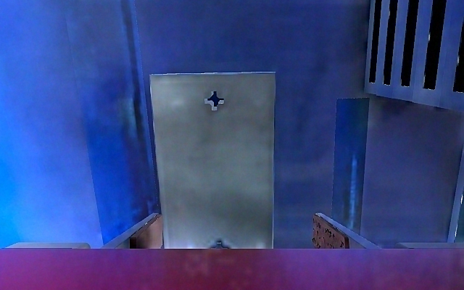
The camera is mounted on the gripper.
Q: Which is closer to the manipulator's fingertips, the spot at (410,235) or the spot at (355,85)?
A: Closer one's the spot at (355,85).
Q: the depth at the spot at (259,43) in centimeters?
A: I'd estimate 26.8 centimeters.
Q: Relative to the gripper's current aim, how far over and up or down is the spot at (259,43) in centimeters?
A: Shift 2.1 centimeters to the right and 14.6 centimeters up.
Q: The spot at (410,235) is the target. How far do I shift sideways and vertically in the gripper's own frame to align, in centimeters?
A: To line the gripper up with the spot at (410,235) in its own frame, it should move 18.0 centimeters to the right and 3.6 centimeters down.
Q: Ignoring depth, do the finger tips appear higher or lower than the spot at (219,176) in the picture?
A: In the picture, the finger tips appear lower than the spot at (219,176).
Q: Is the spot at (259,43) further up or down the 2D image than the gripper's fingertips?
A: The spot at (259,43) is further up in the 2D image.
